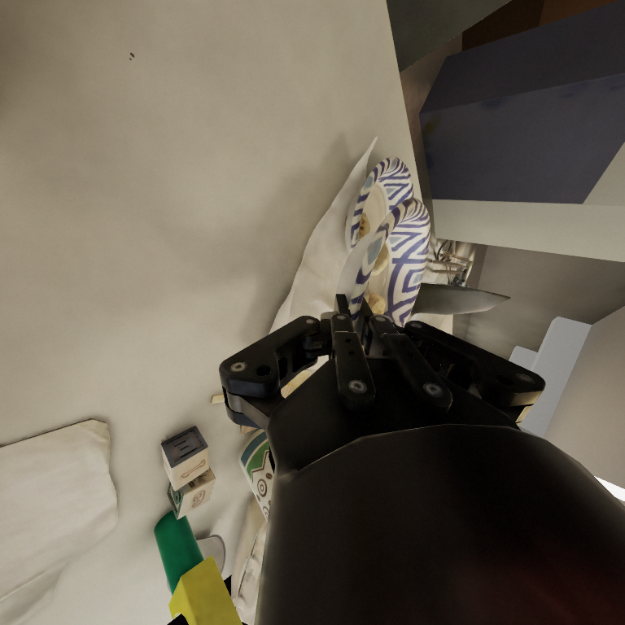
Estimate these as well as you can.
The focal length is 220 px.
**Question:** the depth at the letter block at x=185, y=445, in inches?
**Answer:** 7.8 inches

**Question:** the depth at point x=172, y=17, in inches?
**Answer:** 4.6 inches

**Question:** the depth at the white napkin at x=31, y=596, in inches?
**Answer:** 6.4 inches

